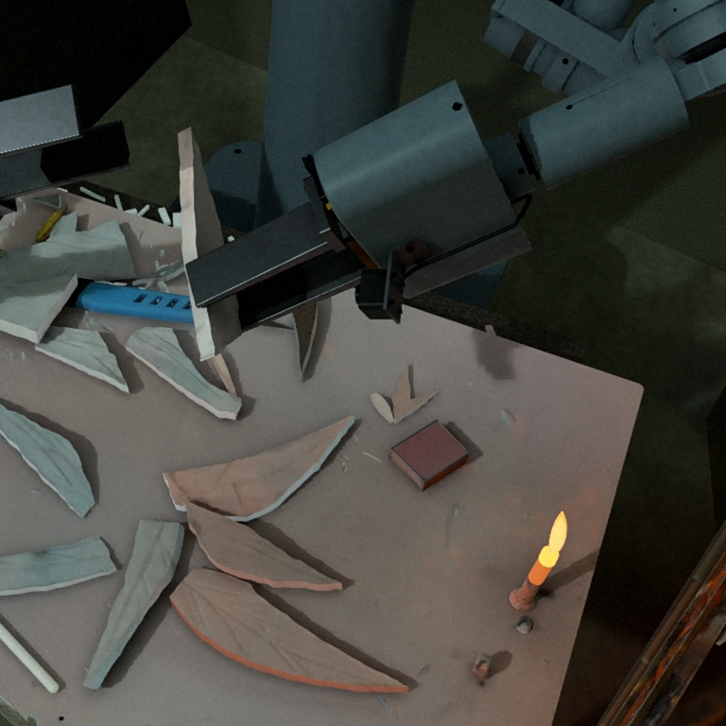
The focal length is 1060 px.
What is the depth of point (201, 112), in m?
2.371
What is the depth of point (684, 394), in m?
1.863
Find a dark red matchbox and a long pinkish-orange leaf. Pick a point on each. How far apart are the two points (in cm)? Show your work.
Dark red matchbox: pixel (421, 464), depth ~ 82.4 cm
Long pinkish-orange leaf: pixel (257, 490), depth ~ 80.6 cm
Difference in the image plane ~ 12.9 cm
Depth difference = 82.4 - 80.6 = 1.8 cm
Distance = sqrt(difference in the image plane**2 + depth difference**2) = sqrt(12.9**2 + 1.8**2) = 13.0 cm
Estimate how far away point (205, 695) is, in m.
0.710
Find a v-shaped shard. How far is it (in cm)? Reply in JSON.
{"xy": [399, 402], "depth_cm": 87.9}
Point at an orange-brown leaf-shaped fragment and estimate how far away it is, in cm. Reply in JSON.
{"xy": [252, 635], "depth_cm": 72.6}
